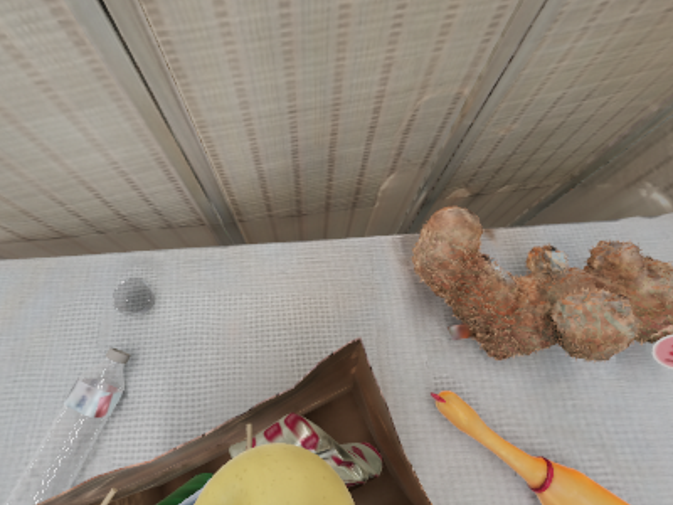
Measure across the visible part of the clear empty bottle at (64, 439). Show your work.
True size ≈ 5.7 cm
Edge pixels: (47, 430), (87, 453)
Size in pixels = √((87 - 47)² + (453 - 430)²) = 46 px
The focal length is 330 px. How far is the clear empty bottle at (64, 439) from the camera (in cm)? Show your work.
Distance from the camera = focal length × true size / size in pixels = 330 × 5.7 / 46 = 40.9 cm
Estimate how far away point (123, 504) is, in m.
0.352
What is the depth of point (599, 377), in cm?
46.7
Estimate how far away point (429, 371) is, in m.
0.476
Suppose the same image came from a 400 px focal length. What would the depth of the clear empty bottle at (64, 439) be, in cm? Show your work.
Distance from the camera = focal length × true size / size in pixels = 400 × 5.7 / 46 = 49.6 cm
